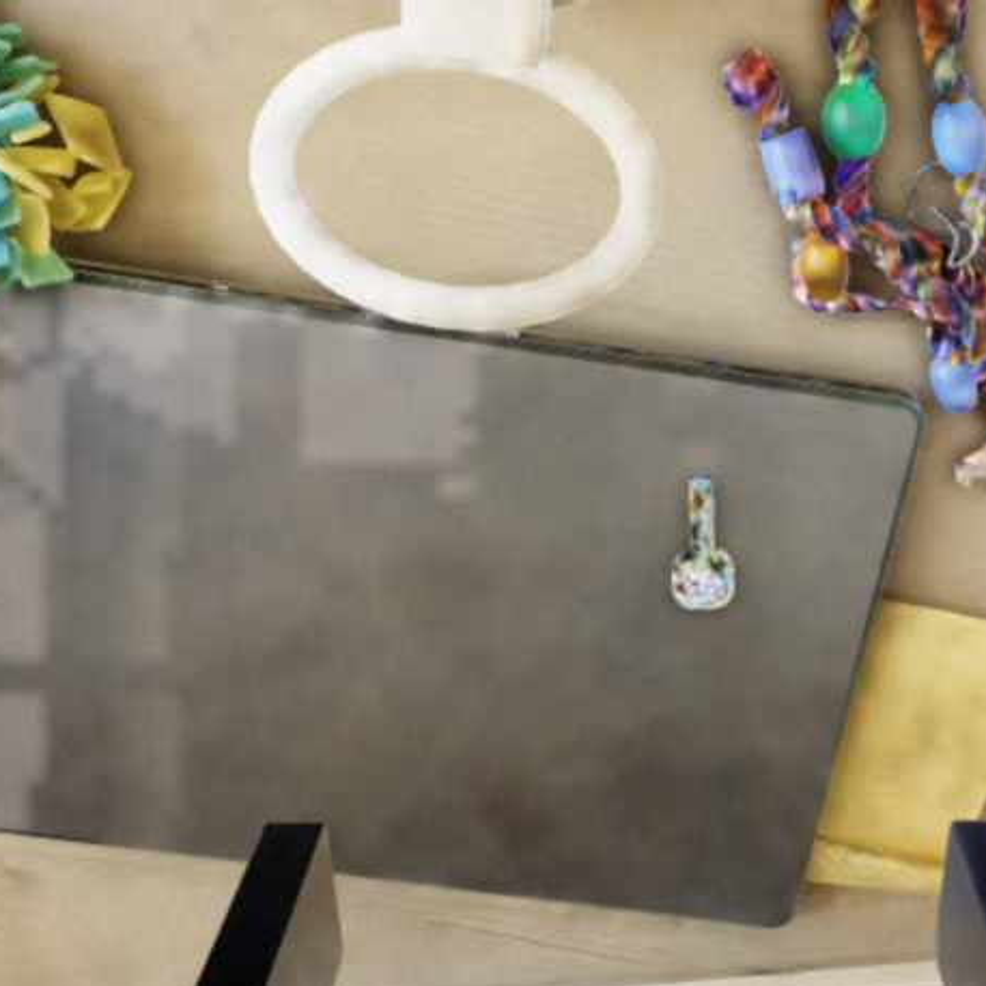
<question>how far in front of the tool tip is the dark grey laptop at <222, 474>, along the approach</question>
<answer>29.7 cm</answer>
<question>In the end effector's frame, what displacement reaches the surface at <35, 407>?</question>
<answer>left 21.7 cm; down 4.5 cm; forward 29.7 cm</answer>
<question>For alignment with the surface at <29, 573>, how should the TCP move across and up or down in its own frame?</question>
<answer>left 23.3 cm; down 11.2 cm</answer>
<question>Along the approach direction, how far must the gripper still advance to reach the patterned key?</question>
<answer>29.4 cm</answer>
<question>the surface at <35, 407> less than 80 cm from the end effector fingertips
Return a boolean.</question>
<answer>true</answer>
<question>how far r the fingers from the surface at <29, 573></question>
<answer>39.4 cm</answer>
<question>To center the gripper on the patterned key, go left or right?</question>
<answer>right</answer>
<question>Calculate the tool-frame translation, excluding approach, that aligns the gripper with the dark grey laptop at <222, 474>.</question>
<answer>left 15.4 cm; down 7.1 cm</answer>
